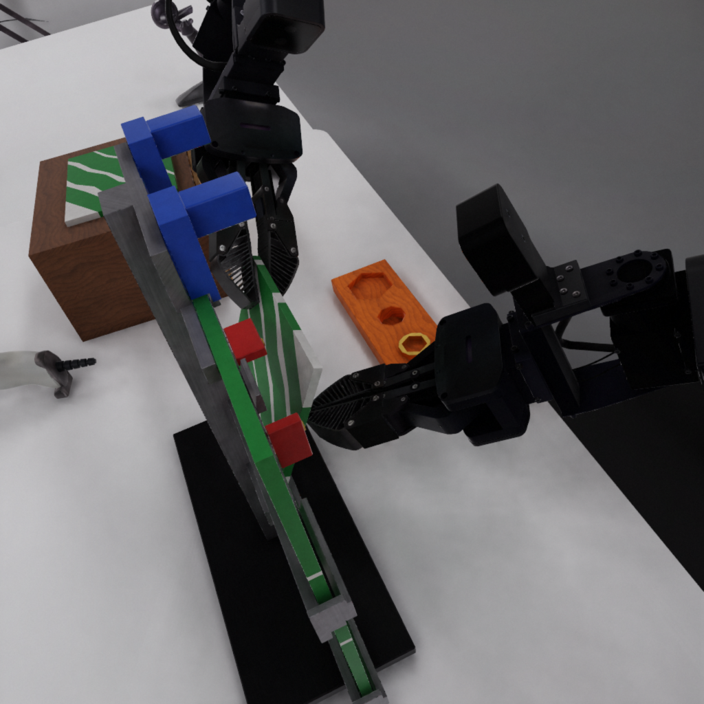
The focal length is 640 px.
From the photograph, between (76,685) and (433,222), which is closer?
(76,685)

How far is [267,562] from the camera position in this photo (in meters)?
0.489

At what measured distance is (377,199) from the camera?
0.841 meters

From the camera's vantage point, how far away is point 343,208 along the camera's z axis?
0.838 meters

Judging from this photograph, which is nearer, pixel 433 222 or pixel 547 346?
pixel 547 346

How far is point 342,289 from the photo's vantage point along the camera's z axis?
2.274 feet

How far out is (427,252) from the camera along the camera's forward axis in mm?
1985

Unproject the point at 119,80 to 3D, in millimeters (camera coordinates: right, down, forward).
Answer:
(-516, -602, 1426)

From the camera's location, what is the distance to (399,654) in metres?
0.427

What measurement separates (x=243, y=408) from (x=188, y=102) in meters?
1.173

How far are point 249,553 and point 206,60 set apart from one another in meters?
0.406

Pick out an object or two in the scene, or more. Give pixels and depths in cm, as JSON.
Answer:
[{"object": "green striped slab", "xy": [344, 637], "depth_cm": 32.9}]

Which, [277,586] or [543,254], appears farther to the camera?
[543,254]

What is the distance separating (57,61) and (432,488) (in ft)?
5.119

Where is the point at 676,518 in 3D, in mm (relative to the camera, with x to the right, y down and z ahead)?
(483, 248, 959)

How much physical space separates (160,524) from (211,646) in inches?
4.70

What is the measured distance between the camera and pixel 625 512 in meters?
0.484

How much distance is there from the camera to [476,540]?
487mm
